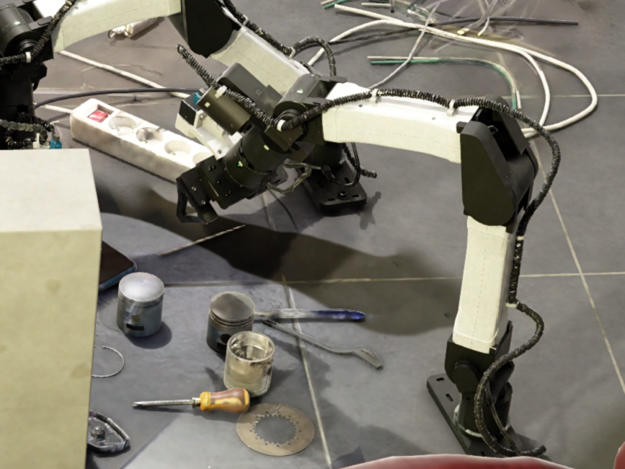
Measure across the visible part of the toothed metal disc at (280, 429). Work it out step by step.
True size ~ 9.7 cm
Edges: (236, 429), (314, 429)
Size in pixels = 314 - 236 = 78 px
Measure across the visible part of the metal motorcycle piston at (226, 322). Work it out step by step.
True size ~ 5.7 cm
Edges: (208, 320), (252, 326)
Size in pixels = sqrt((252 - 208)**2 + (326 - 320)**2) = 44 px
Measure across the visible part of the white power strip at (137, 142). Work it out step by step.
True size ~ 6.3 cm
Edges: (129, 162), (147, 122)
Size in pixels = sqrt((147 - 129)**2 + (162 - 122)**2) = 44 px
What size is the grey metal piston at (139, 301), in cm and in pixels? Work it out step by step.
True size ~ 8.1 cm
Edges: (137, 336), (142, 272)
Size in pixels = sqrt((142 - 137)**2 + (336 - 272)**2) = 64 px
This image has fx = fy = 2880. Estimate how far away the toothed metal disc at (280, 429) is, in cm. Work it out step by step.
Distance = focal length * true size / size in pixels = 2880 * 9.7 / 78 = 358.2 cm
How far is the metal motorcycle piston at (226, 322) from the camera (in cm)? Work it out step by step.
Distance = focal length * true size / size in pixels = 2880 * 5.7 / 44 = 373.1 cm
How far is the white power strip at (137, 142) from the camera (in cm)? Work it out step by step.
Distance = focal length * true size / size in pixels = 2880 * 6.3 / 44 = 412.4 cm
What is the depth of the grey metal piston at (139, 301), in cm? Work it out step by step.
Distance = focal length * true size / size in pixels = 2880 * 8.1 / 64 = 364.5 cm
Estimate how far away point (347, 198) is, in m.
3.931
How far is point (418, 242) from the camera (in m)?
3.900
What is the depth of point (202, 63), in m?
4.190
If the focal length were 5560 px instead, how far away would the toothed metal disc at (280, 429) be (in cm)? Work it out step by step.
Distance = focal length * true size / size in pixels = 5560 * 9.7 / 78 = 691.4 cm
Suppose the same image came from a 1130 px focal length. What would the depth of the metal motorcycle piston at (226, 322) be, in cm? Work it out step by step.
Distance = focal length * true size / size in pixels = 1130 * 5.7 / 44 = 146.4 cm
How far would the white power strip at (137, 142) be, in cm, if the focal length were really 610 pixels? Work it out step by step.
Distance = focal length * true size / size in pixels = 610 * 6.3 / 44 = 87.3 cm
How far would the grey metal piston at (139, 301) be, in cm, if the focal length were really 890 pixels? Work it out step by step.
Distance = focal length * true size / size in pixels = 890 * 8.1 / 64 = 112.6 cm
